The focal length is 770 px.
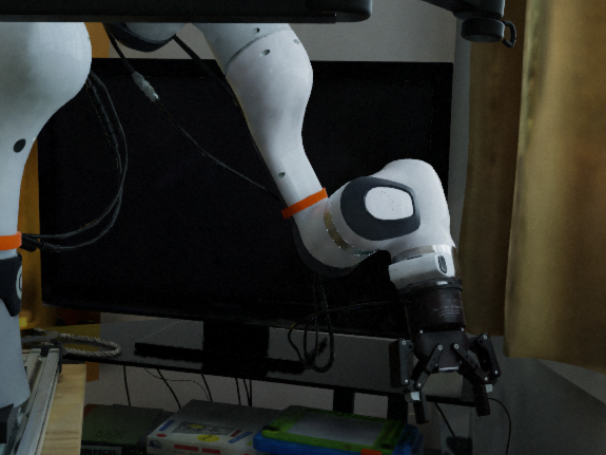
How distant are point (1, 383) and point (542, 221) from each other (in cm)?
82.6

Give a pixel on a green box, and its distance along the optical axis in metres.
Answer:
[126, 429], 1.838 metres

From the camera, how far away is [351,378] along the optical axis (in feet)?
5.50

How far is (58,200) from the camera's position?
193.8 centimetres

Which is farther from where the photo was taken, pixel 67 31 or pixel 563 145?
pixel 563 145

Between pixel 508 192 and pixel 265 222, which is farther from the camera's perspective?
pixel 265 222

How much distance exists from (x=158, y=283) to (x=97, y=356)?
23.3cm

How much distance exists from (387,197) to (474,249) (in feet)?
1.41

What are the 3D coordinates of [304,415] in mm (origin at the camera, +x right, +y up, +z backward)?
(3, -436, -1792)

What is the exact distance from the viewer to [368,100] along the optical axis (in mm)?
1701

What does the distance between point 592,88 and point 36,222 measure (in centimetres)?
159.6

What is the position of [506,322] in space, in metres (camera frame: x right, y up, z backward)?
(0.327, -0.152, -1.220)

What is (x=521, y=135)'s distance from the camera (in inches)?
46.59

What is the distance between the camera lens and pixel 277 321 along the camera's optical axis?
182.3 centimetres

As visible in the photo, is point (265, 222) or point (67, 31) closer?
point (67, 31)

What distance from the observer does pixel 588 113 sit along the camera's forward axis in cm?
119.1

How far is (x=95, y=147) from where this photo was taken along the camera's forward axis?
6.204 feet

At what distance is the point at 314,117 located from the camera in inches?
68.44
